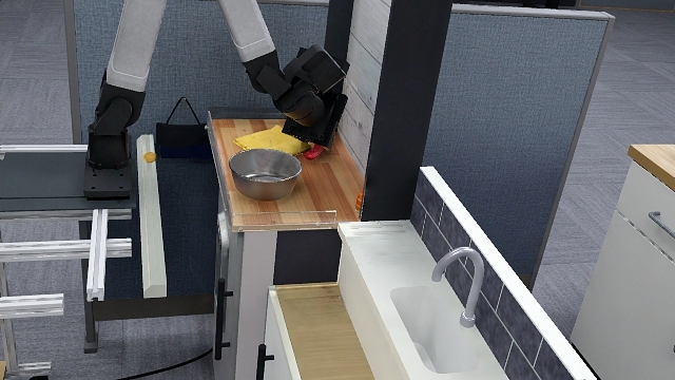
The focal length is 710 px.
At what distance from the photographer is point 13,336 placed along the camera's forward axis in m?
1.433

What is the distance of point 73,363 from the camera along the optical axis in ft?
5.286

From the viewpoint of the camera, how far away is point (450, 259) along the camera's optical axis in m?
0.866

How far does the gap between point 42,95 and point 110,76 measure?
203.6cm

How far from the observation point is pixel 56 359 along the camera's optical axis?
1617 mm

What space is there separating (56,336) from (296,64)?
3.189ft

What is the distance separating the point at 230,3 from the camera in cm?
105.4

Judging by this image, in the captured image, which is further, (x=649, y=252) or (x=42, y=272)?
(x=42, y=272)

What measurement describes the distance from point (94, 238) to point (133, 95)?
0.226 m

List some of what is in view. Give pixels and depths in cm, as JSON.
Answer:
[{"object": "silver metal bowl", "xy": [275, 177], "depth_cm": 122.4}]

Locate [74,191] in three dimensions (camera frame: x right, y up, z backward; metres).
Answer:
(-0.405, -0.002, -1.093)

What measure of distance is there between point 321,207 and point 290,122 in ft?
0.629

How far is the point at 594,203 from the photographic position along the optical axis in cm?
261.3

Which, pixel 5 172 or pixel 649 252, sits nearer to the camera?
pixel 5 172

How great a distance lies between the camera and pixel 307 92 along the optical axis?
3.768 ft

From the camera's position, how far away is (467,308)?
919mm

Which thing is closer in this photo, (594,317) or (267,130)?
(267,130)

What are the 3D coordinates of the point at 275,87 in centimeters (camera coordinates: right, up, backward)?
(-9.7, 16.2, -112.1)
